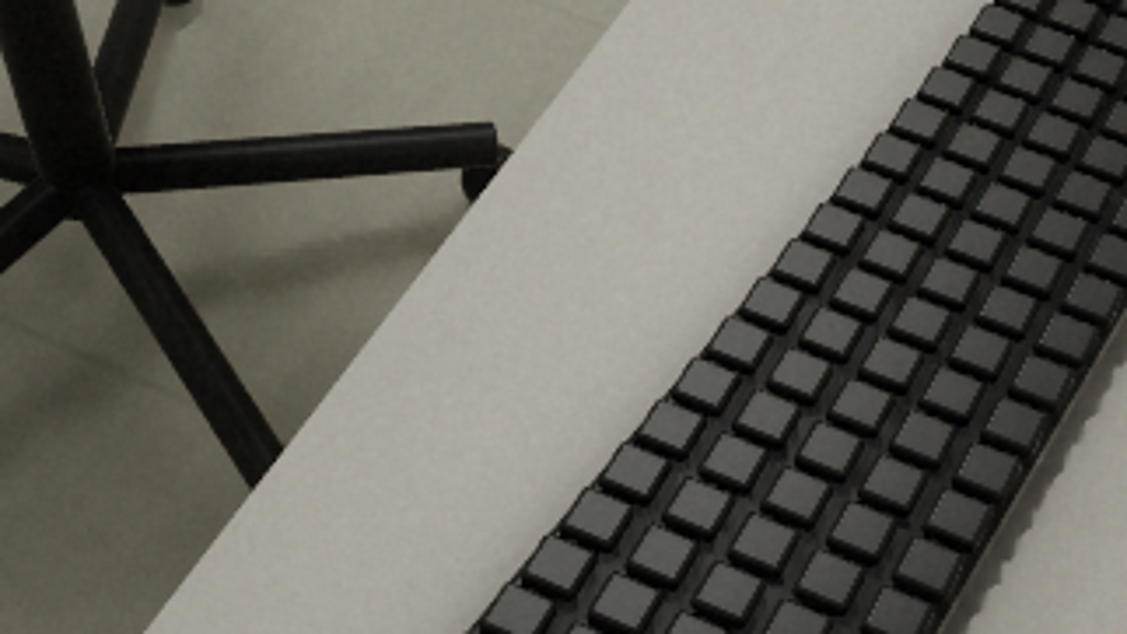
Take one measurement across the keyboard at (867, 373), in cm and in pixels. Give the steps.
Physical span ≈ 9.1 cm
Edges: (744, 301), (1035, 471)
Span in the image = √((1035 - 744)² + (471 - 301)²) = 337 px
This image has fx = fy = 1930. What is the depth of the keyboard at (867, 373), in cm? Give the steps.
Depth = focal length × physical span / span in the image = 1930 × 9.1 / 337 = 52.1 cm
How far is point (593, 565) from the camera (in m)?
0.47
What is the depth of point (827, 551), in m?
0.48
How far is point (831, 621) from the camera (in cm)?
46.9
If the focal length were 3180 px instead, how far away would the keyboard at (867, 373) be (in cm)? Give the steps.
Depth = focal length × physical span / span in the image = 3180 × 9.1 / 337 = 85.9 cm
